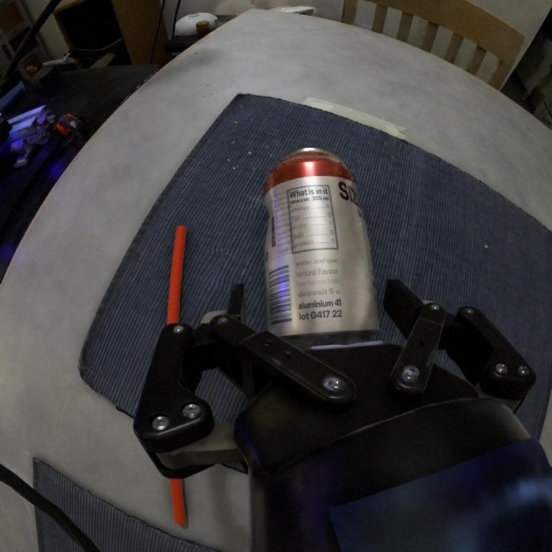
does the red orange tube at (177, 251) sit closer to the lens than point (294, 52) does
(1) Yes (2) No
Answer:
1
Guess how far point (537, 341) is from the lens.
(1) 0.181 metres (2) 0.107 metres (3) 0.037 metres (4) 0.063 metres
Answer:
1
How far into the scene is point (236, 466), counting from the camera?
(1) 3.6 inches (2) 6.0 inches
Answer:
2
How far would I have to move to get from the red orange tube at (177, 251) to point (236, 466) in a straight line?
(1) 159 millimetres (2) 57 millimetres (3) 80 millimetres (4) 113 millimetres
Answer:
1
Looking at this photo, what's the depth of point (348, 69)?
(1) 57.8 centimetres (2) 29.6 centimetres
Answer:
2
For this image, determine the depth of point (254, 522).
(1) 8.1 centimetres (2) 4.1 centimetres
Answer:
2
